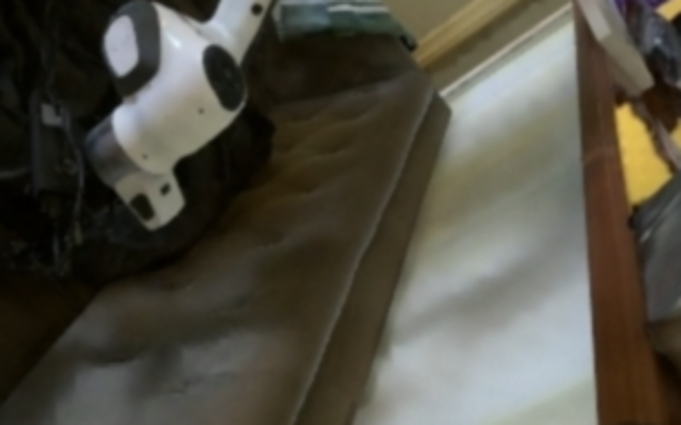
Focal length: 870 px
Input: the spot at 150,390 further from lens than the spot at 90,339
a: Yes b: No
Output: b
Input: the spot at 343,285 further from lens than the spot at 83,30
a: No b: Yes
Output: a
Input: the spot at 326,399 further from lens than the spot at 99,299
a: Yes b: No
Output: b
